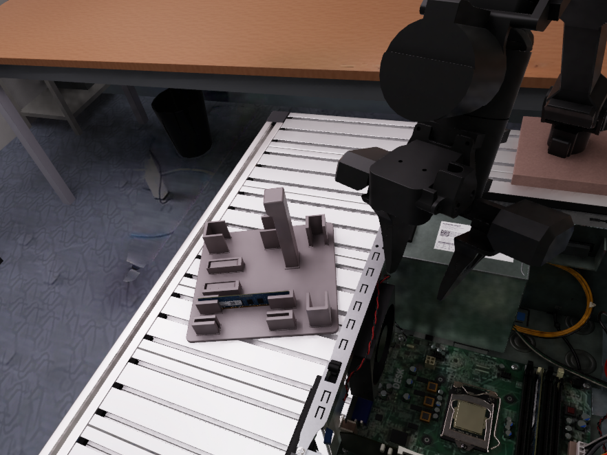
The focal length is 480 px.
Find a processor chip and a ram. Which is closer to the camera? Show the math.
Processor chip: at (464, 414), depth: about 53.2 cm
Ram: at (230, 301), depth: about 69.7 cm
Depths: 53.2 < 69.7
Closer: processor chip
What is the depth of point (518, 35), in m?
0.33
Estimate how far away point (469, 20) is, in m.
0.28
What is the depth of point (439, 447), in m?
0.52
